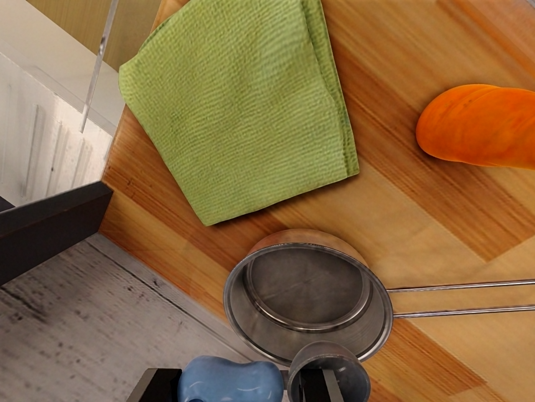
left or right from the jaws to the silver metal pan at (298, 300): right
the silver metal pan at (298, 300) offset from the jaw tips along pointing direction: 5.9 centimetres
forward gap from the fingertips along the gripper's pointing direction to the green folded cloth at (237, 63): 1.9 centimetres
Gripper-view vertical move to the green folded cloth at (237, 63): up
